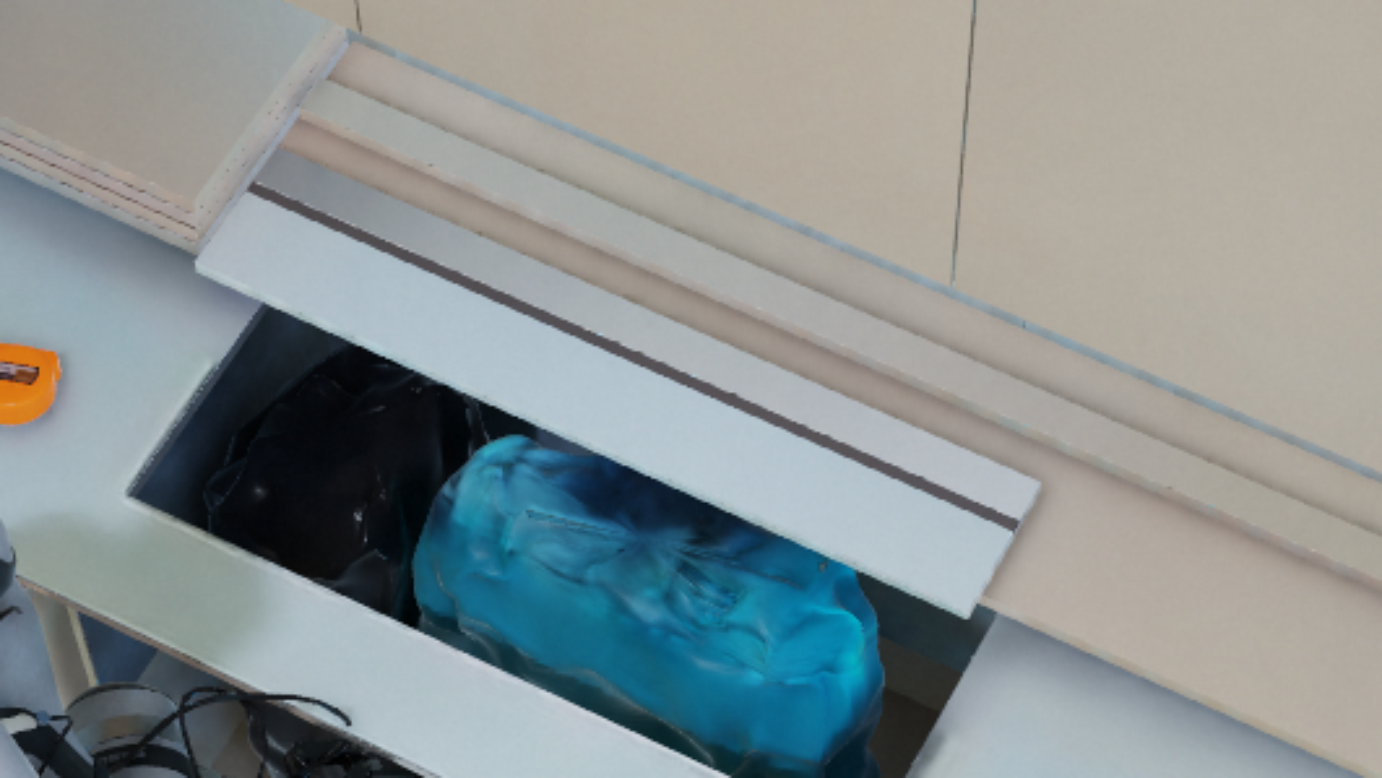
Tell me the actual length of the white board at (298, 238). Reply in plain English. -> I make the white board at (298, 238) about 0.71 m.
